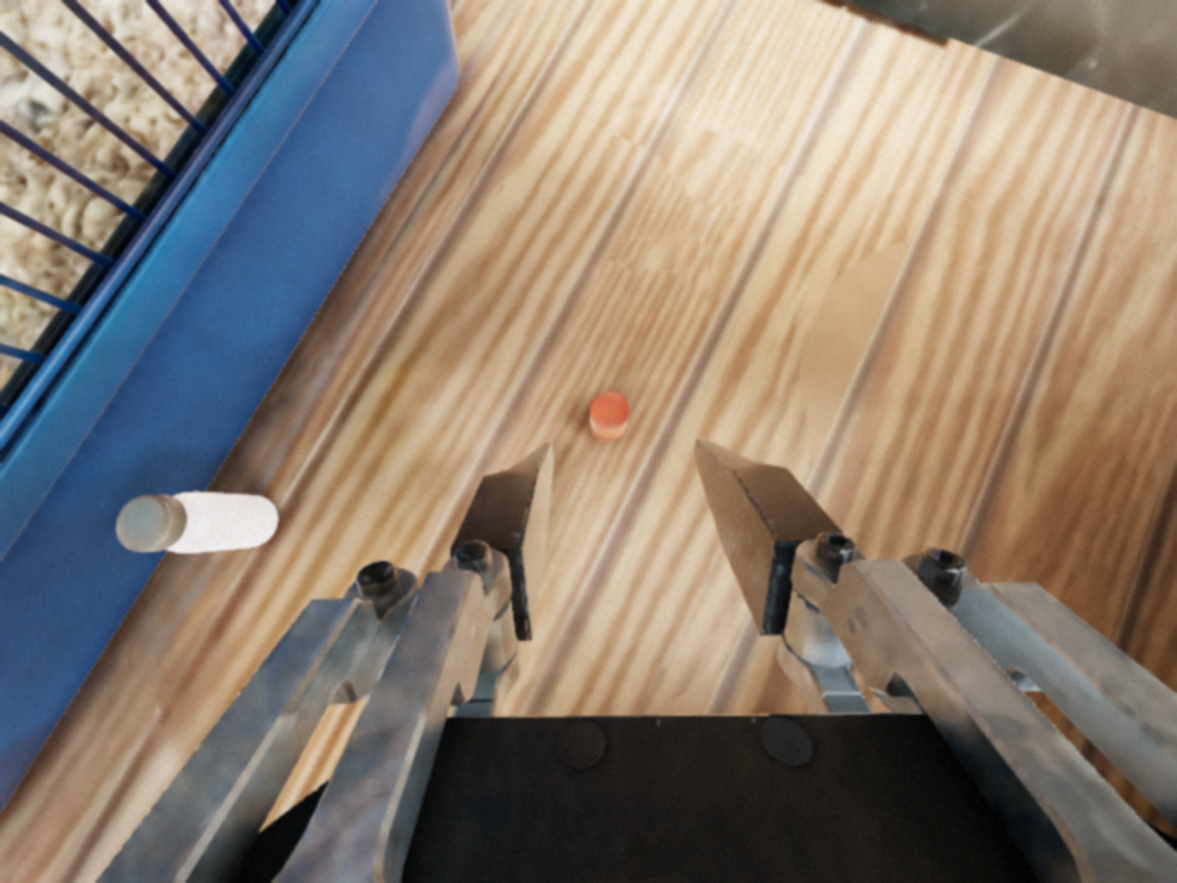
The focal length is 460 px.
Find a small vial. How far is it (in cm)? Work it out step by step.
Pixel: (158, 525)
Edges: (196, 492), (196, 551)
Apparent size = 551 - 492 = 59 px
Real size ~ 2.2 cm
Depth = focal length * real size / apparent size = 460 * 2.2 / 59 = 17.2 cm
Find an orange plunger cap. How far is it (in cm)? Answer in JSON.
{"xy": [616, 420], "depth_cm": 18.8}
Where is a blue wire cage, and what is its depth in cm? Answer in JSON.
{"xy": [249, 259], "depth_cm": 17.5}
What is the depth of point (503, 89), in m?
0.24
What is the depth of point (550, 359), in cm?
21.8
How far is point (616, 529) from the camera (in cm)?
20.5
